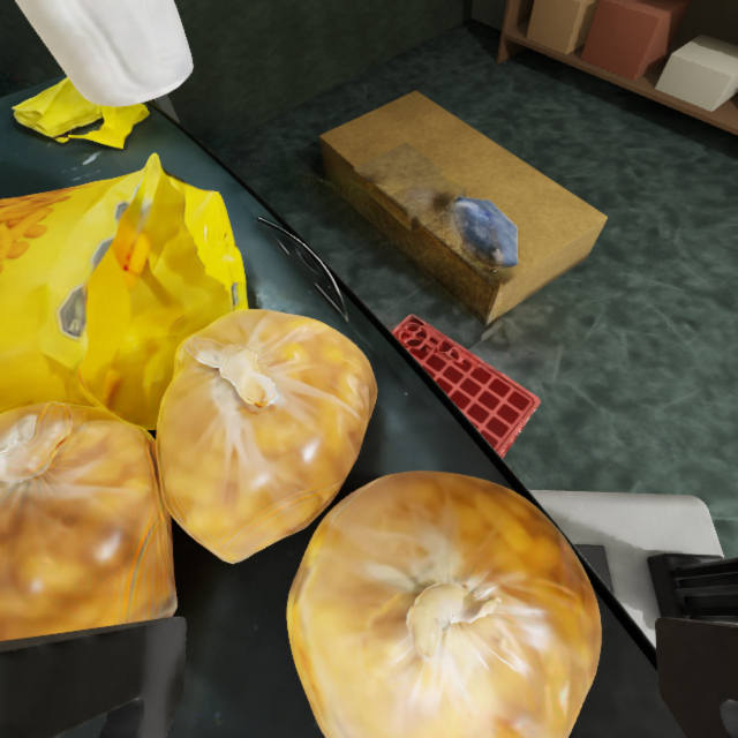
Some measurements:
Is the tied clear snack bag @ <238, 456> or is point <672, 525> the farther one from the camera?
Point <672, 525>, it's more distant.
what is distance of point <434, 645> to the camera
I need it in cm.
15.7cm from the camera.
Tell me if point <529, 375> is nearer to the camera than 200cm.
Yes
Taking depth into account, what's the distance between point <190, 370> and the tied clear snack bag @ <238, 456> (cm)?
My estimate is 6.5cm.
